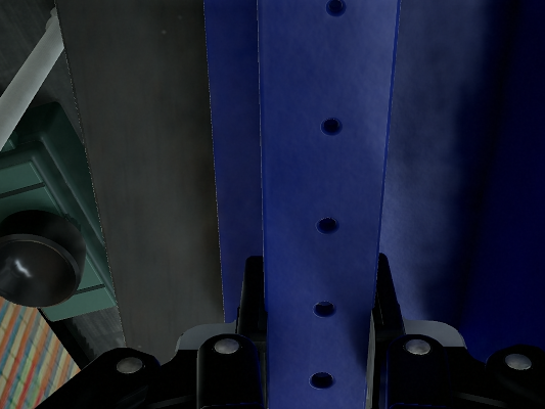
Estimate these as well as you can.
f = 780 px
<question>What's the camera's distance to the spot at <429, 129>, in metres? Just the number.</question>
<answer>0.227</answer>
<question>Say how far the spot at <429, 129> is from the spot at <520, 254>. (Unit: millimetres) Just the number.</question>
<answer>48</answer>
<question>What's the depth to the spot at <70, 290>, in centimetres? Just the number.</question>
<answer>123.8</answer>
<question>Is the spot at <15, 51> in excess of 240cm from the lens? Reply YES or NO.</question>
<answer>NO.</answer>
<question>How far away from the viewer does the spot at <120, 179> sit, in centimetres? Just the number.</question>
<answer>26.1</answer>
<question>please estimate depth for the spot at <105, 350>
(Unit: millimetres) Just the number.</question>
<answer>1666</answer>
